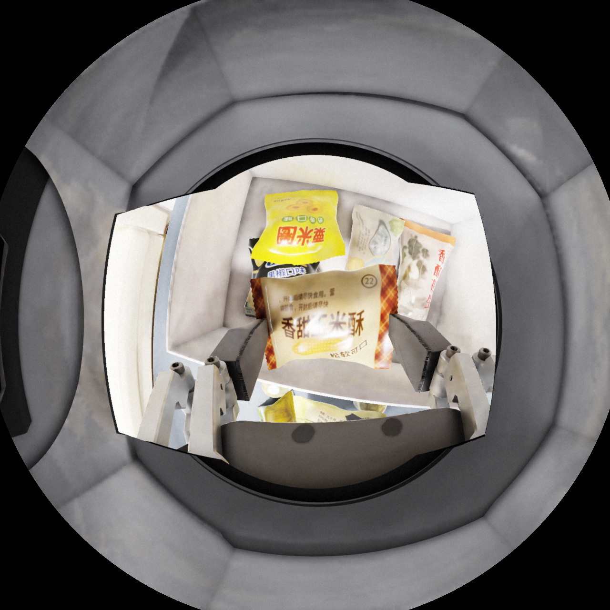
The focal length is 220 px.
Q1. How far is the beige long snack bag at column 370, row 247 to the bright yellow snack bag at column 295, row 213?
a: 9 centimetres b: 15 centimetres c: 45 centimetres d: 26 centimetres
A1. a

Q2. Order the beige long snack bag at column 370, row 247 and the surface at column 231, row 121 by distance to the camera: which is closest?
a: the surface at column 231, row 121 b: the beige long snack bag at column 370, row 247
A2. a

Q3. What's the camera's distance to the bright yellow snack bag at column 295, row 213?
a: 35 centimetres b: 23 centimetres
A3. b

